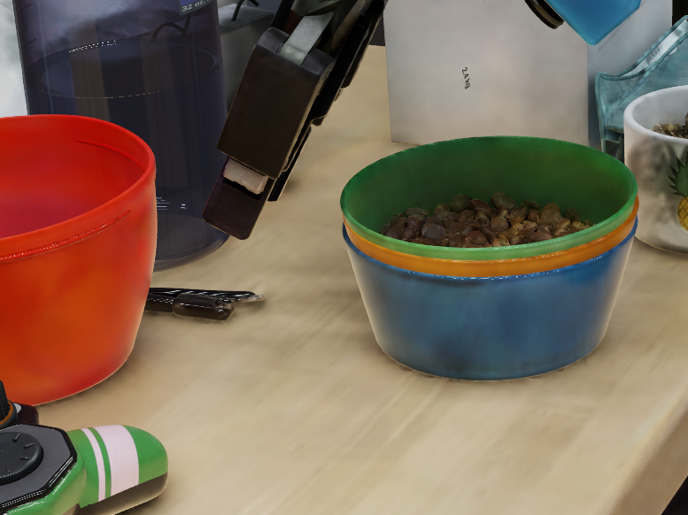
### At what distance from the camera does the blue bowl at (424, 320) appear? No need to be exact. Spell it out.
Sixty-nine centimetres.

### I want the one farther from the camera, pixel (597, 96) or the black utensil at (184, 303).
Pixel (597, 96).

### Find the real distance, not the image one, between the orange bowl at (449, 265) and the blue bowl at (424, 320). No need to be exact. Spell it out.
Three centimetres.

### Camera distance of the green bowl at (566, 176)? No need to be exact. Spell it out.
Seventy-six centimetres.

